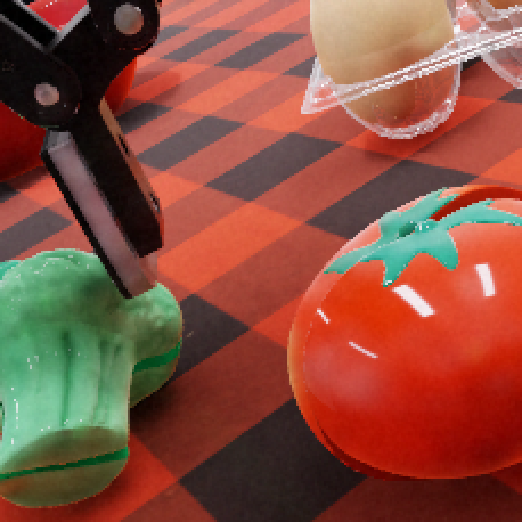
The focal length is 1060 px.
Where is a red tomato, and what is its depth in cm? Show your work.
Location: (413, 331)
Edge pixels: (408, 235), (520, 460)
Size in the image = √((520 - 408)² + (460 - 235)²) = 251 px
Actual size ≈ 4.0 cm
Depth = focal length · actual size / size in the image = 1060 · 4.0 / 251 = 16.9 cm
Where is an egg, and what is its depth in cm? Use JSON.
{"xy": [400, 10], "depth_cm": 31.7}
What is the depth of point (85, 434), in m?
0.21
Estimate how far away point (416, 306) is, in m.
0.16
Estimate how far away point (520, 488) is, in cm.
18.3
